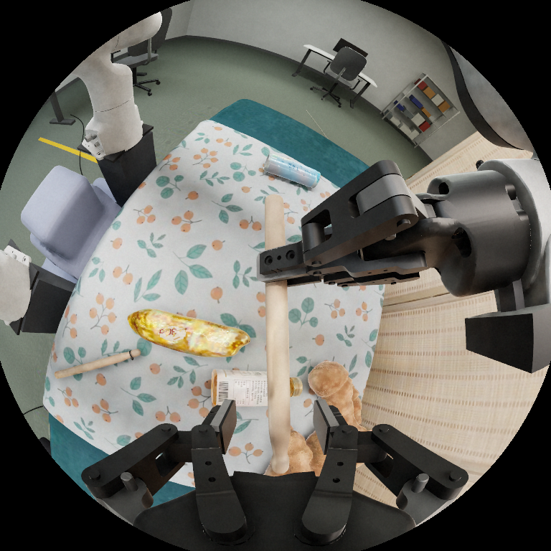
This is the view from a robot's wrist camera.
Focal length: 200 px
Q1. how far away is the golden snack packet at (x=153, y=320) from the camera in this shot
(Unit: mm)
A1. Close to 278 mm.

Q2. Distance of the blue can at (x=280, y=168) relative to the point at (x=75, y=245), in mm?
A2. I get 621 mm.

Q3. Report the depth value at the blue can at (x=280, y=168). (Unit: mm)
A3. Roughly 456 mm from the viewpoint.

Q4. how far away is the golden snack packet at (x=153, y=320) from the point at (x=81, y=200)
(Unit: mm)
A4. approx 412 mm

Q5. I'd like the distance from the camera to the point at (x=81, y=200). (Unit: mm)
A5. 315 mm.

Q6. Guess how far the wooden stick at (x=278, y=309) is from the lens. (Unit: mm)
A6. Close to 133 mm.

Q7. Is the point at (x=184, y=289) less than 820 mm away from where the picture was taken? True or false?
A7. true

